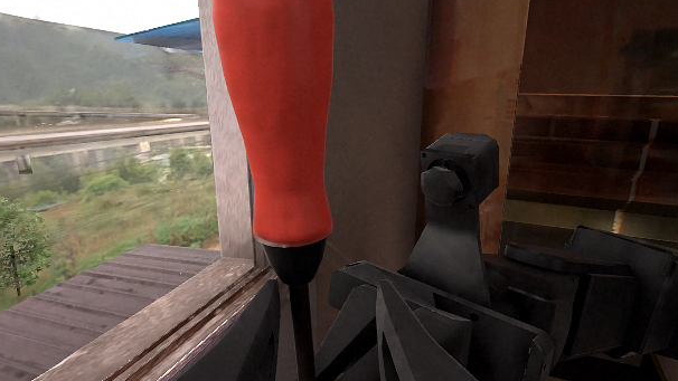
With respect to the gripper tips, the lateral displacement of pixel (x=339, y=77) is one centimetre right.
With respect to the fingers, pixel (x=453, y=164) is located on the right.
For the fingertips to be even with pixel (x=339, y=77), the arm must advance forty-four centimetres.
